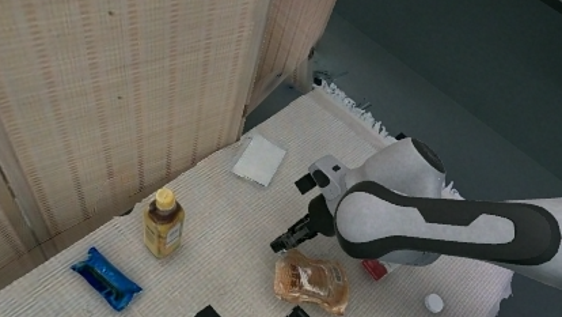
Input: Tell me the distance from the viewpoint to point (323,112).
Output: 1.187 m
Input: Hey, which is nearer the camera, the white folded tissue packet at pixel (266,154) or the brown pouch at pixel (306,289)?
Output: the brown pouch
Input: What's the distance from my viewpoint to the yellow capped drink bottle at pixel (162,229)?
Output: 0.724 m
